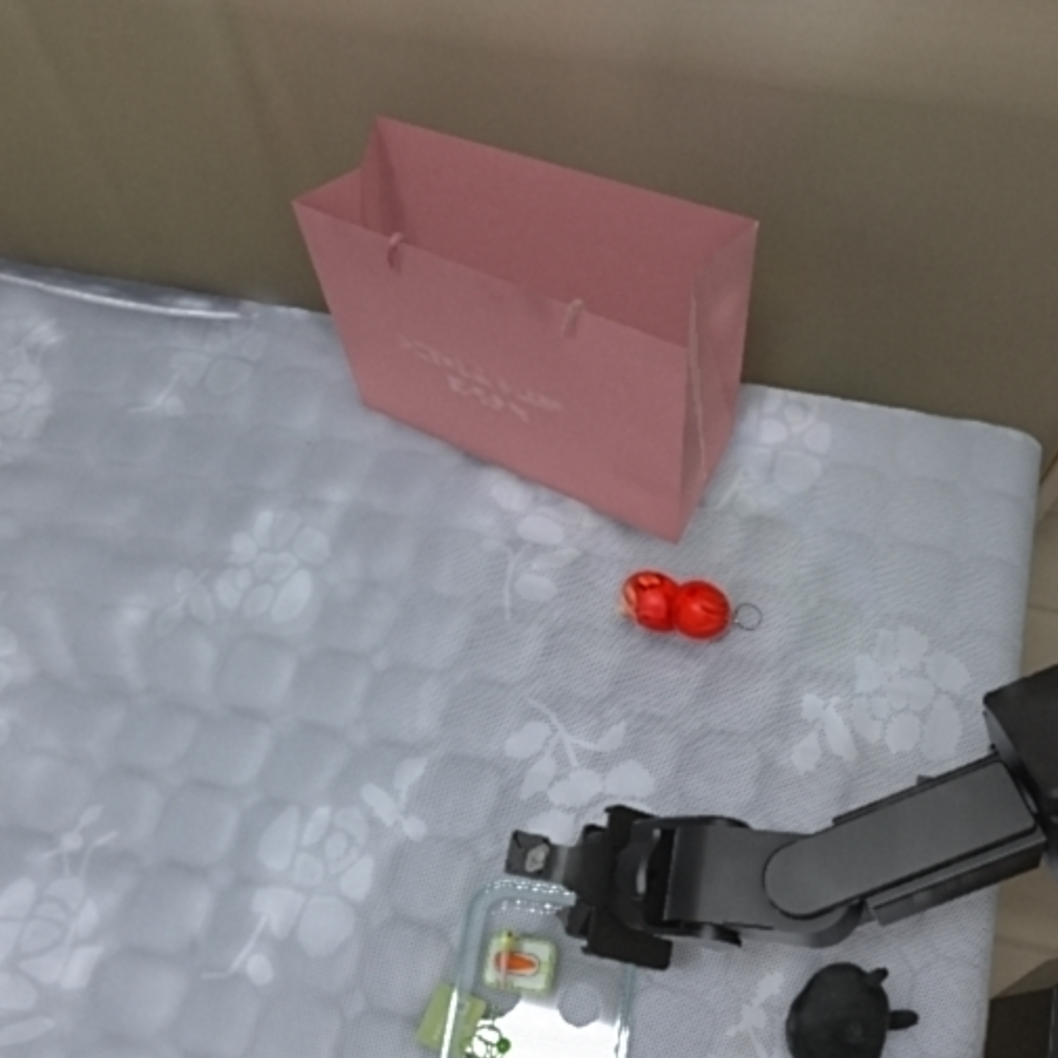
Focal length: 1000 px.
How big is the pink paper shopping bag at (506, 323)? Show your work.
True span ≈ 36.8 cm
Edges: (316, 271), (739, 388)
Span in the image = √((739 − 316)² + (388 − 271)²) = 439 px
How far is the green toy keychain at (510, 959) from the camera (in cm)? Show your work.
True span ≈ 5.2 cm
Edges: (486, 955), (552, 966)
Span in the image = √((552 − 486)² + (966 − 955)²) = 67 px
Distance from the camera = focal length × true span / span in the image = 1000 × 5.2 / 67 = 77.6 cm
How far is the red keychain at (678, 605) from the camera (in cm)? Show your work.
True span ≈ 9.9 cm
Edges: (620, 593), (730, 617)
Span in the image = √((730 − 620)² + (617 − 593)²) = 113 px
Distance from the camera = focal length × true span / span in the image = 1000 × 9.9 / 113 = 87.6 cm
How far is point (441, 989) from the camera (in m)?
0.770
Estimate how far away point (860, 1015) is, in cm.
71.8
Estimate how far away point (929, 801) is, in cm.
55.4
